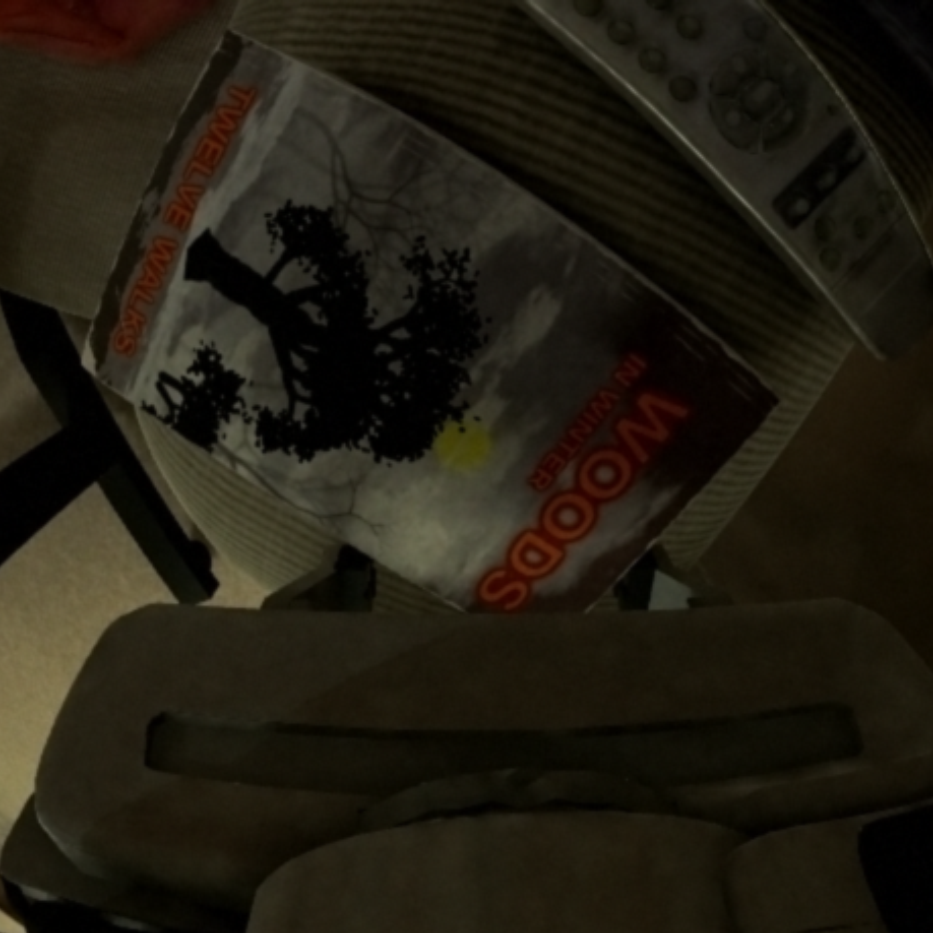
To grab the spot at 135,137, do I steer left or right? Left, I think.
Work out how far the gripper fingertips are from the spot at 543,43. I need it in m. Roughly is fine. The fingertips are 0.16 m from the spot at 543,43.
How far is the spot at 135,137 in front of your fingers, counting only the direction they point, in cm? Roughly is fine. 28 cm more.
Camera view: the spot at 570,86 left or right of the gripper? Looks like right.
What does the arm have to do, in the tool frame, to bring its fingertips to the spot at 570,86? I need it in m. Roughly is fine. In the end effector's own frame, reaching the spot at 570,86 takes a move of 0.02 m to the right, 0.14 m up and 0.01 m forward.
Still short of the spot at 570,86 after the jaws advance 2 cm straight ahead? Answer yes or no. No.
